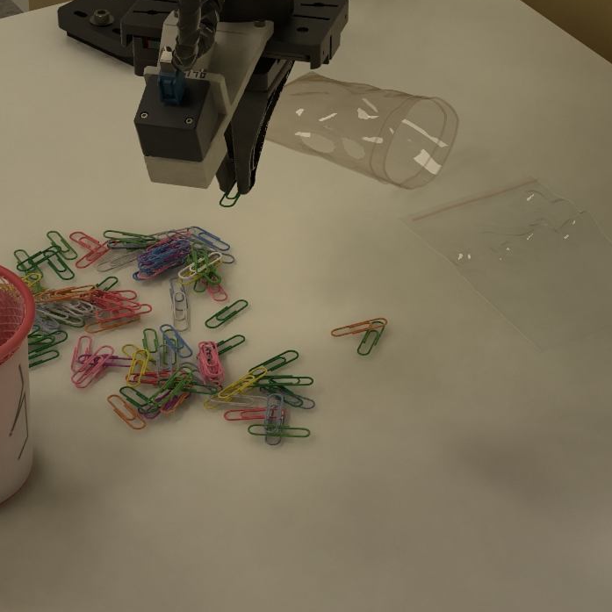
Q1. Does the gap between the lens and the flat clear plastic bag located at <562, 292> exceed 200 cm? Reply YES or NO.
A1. NO.

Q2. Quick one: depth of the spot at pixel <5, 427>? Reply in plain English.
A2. I'd estimate 96.9 cm.

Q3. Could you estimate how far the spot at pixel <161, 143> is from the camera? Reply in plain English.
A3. Close to 94.7 cm.

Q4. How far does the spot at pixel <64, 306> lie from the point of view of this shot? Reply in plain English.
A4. I'd say 111.3 cm.

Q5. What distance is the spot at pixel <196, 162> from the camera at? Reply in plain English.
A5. Approximately 95.4 cm.

